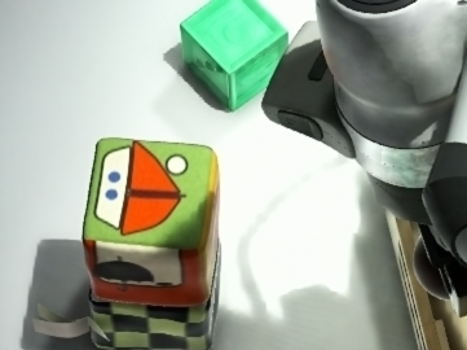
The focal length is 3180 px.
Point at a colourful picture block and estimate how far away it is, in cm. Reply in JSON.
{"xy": [153, 205], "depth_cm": 200.9}
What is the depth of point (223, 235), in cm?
217.6
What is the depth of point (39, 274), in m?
2.162
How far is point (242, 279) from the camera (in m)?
2.161
